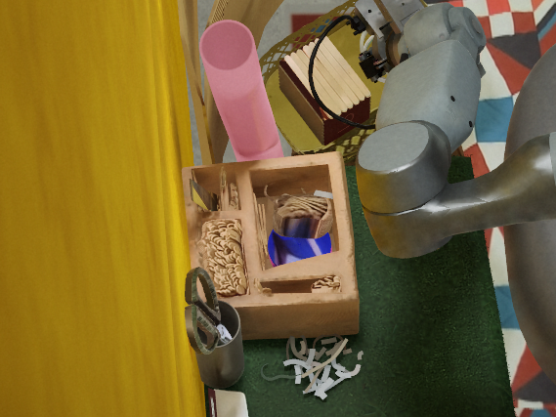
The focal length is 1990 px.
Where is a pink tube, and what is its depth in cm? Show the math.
Location: (232, 64)
Opposite edges: (214, 98), (263, 85)
Apparent size = √((263 - 214)² + (98 - 85)²) = 51 px
Actual size ≈ 5.9 cm
Depth = focal length · actual size / apparent size = 1990 · 5.9 / 51 = 230.2 cm
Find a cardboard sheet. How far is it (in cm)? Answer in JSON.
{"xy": [188, 21], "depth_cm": 255.3}
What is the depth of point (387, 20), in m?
2.44
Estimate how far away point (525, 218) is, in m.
2.01
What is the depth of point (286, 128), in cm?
264.8
